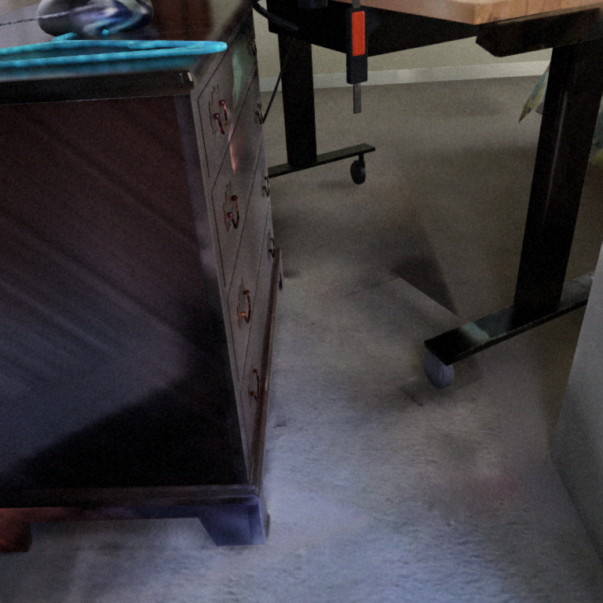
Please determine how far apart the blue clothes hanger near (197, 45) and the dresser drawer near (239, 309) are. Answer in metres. 0.397 metres
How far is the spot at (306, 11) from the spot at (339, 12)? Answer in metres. 0.154 metres
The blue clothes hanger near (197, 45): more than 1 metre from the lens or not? no
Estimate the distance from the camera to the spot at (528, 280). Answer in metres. 1.316 metres
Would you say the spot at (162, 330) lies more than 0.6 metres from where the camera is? yes
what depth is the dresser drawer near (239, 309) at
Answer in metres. 0.964 metres
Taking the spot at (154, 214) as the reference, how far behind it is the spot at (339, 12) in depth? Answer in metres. 0.630 metres
